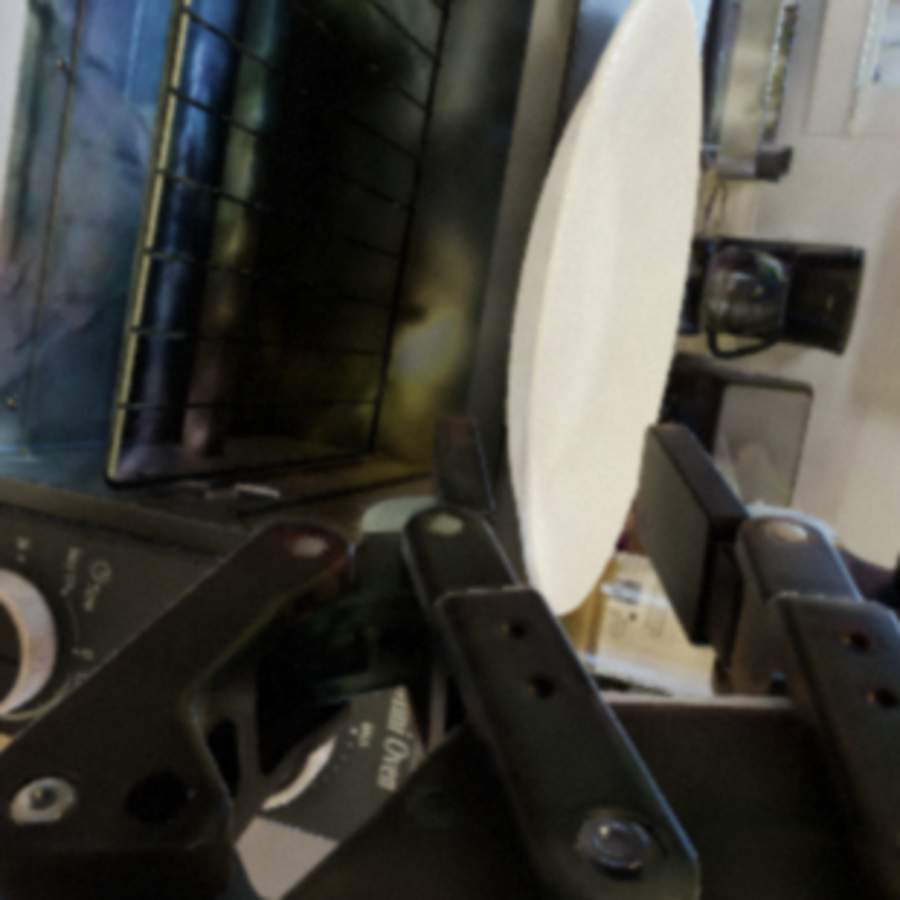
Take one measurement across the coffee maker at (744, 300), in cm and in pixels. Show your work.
True span ~ 20.2 cm
Endpoints: (735, 359), (753, 250)
Span in the image = sqrt((753 - 735)**2 + (359 - 250)**2) = 110 px
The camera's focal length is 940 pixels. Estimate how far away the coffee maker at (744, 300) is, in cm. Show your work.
Distance from the camera = focal length * true span / span in the image = 940 * 20.2 / 110 = 172.6 cm
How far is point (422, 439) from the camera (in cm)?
45.7
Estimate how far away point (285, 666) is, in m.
0.126
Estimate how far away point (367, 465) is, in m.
0.434
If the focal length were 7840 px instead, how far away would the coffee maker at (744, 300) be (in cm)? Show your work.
Distance from the camera = focal length * true span / span in the image = 7840 * 20.2 / 110 = 1439.7 cm
